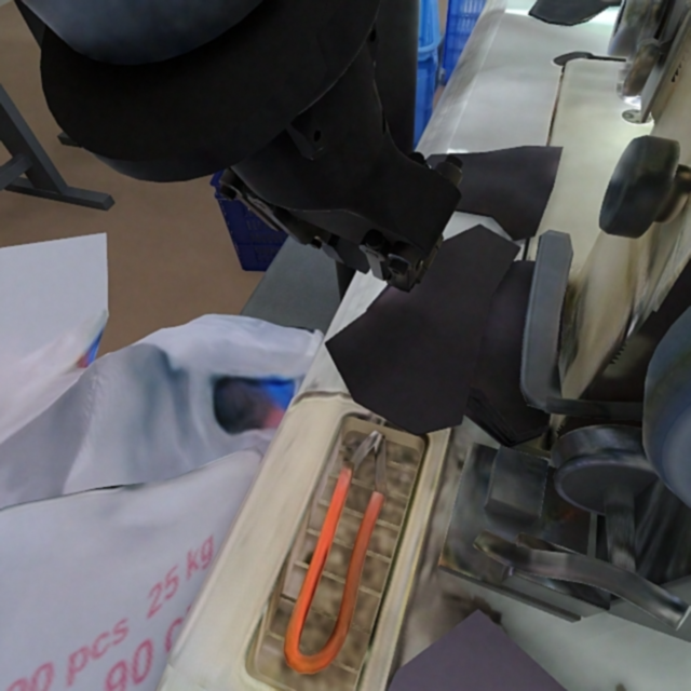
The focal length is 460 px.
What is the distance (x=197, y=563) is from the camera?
261 millimetres

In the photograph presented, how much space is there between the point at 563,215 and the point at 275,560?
0.318 m

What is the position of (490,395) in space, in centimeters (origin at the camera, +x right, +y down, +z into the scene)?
(8.0, 2.8, 25.1)

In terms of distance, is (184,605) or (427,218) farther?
(184,605)

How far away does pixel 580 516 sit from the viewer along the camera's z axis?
21.7 centimetres

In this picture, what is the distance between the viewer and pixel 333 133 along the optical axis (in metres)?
0.111

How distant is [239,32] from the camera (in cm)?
8.2

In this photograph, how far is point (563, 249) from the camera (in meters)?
0.268

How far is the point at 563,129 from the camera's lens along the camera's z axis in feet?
1.390

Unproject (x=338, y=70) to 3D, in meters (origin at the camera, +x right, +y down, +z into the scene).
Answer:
(-0.001, -0.052, 0.087)

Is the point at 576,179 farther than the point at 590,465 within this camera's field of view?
Yes

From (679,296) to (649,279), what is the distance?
0.021m

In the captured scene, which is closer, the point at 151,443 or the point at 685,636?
the point at 685,636

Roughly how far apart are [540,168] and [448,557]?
0.322 m

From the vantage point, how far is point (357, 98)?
110 millimetres

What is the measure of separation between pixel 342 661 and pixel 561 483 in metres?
0.127

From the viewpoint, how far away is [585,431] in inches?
7.35
